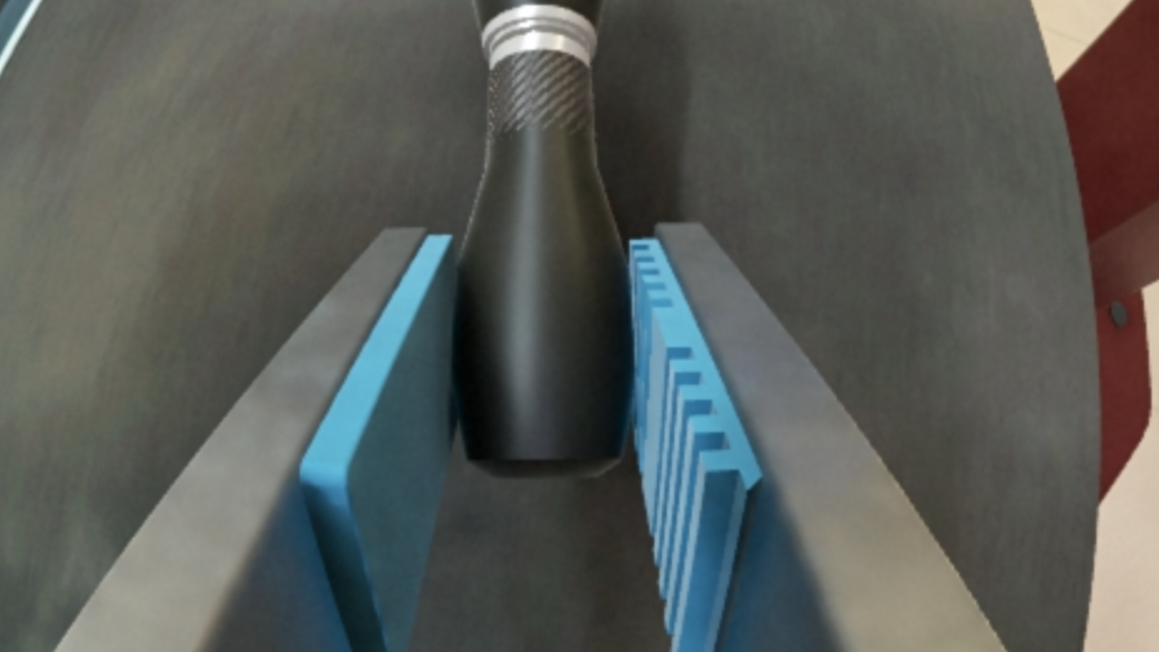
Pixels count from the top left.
The span of the black handle at pixel (543,196) from edge to edge is 19 mm.
